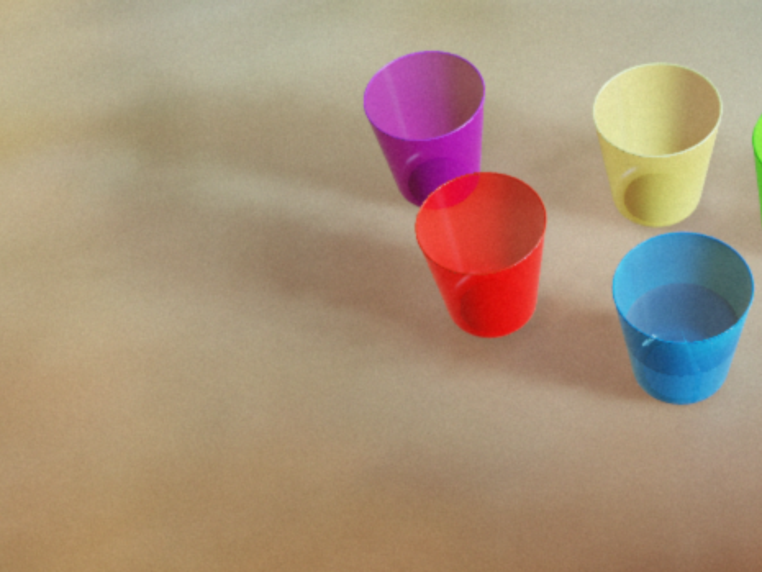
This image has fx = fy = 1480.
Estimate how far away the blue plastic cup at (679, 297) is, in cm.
85.5
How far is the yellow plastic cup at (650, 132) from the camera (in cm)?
92.5
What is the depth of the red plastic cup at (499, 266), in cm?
91.6
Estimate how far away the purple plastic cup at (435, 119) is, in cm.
93.0
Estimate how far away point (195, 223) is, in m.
1.009
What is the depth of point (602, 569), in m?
0.821
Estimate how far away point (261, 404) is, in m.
0.917
